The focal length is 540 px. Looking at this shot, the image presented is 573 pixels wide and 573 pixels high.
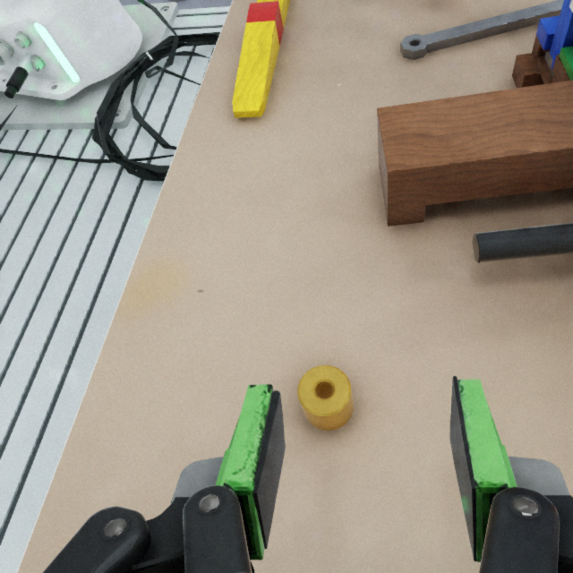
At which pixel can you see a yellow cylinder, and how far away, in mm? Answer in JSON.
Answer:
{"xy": [320, 412], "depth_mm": 254}

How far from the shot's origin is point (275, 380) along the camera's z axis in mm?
293

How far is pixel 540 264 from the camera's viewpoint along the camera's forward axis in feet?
0.996

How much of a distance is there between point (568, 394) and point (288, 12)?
0.386m

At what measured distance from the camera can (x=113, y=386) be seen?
1.006ft

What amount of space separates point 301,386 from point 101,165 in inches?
17.72

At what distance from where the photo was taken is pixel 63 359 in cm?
48.2

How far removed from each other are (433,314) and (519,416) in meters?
0.068

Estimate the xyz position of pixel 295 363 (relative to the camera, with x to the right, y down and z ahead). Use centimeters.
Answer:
(0.5, 4.2, 29.6)

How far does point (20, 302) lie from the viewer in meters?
0.525

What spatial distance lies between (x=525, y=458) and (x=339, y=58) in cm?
37.9

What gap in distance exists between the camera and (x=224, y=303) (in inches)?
12.75

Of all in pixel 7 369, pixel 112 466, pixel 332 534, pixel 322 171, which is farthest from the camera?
pixel 7 369

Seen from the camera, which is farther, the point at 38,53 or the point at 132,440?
the point at 38,53

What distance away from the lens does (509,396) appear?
26.8cm

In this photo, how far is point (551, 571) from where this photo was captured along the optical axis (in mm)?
90

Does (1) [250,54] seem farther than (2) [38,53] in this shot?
No

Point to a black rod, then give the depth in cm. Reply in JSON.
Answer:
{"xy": [483, 243], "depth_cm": 27.2}

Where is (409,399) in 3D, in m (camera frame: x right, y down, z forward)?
(0.063, 0.058, 0.275)

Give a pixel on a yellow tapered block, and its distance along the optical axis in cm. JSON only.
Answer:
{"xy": [270, 30], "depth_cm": 42.7}
